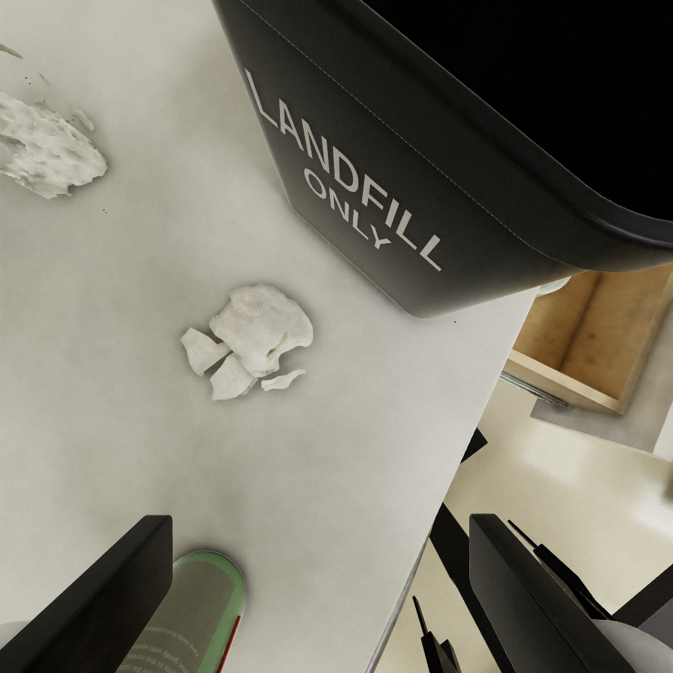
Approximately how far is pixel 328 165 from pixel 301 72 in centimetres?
3.4

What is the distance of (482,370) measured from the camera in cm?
21.3

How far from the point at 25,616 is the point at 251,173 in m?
0.388

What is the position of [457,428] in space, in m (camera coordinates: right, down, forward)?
(0.096, 0.073, 0.209)

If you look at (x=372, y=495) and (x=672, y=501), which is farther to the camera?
(x=672, y=501)

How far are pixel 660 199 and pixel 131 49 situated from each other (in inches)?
15.37

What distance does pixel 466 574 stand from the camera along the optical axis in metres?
0.523

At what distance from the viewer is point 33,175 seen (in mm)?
196

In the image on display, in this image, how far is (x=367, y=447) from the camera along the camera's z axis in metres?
0.208

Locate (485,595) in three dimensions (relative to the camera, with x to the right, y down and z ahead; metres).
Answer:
(0.038, 0.066, 0.067)

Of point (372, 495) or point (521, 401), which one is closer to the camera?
point (372, 495)

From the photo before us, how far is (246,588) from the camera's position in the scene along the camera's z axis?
200 mm

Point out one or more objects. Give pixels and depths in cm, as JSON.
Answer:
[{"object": "white scraps", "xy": [271, 324], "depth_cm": 19.0}]

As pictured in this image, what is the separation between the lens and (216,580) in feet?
0.588

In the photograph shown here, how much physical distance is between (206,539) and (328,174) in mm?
264

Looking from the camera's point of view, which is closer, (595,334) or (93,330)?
(93,330)

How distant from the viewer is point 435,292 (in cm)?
13.9

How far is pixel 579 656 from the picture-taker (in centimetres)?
4.1
